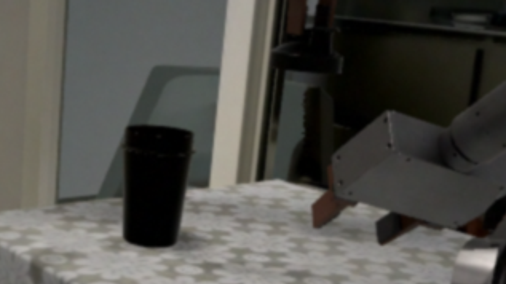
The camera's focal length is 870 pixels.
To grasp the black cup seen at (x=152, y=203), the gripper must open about 74 mm.
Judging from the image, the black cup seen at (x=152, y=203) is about 151 mm long.
